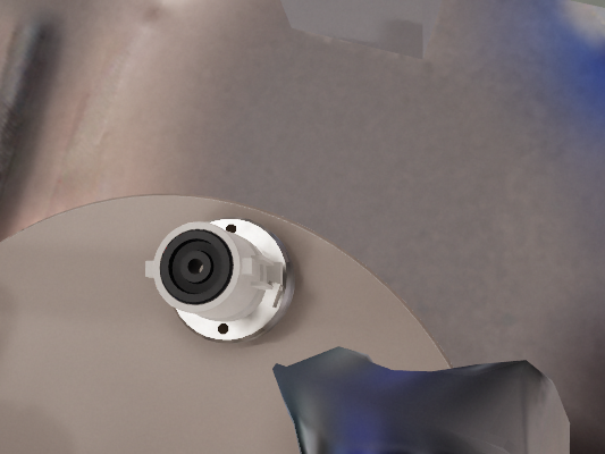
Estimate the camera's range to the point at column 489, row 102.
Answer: It's roughly 446 mm from the lens.
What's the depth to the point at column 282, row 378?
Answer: The camera is 211 mm from the point at column 282, row 378.
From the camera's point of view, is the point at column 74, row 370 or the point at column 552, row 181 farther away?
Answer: Looks like the point at column 552, row 181.
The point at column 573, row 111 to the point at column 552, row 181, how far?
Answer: Around 45 mm.
